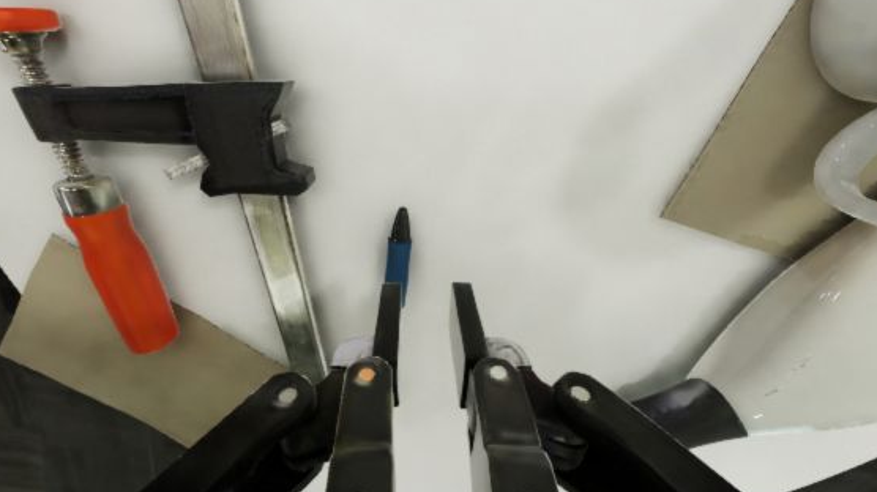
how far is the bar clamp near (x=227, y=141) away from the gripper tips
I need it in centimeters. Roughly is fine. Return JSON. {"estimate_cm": 10}
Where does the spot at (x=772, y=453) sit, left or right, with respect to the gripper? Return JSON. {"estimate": "right"}
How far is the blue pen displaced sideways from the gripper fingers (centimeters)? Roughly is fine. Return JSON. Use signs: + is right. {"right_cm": -1}
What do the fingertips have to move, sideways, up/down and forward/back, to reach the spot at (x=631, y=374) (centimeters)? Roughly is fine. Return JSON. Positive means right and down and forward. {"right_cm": 13, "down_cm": 9, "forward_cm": 4}
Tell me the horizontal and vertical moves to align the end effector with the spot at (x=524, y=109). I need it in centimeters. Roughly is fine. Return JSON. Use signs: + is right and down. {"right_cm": 4, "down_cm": -6}
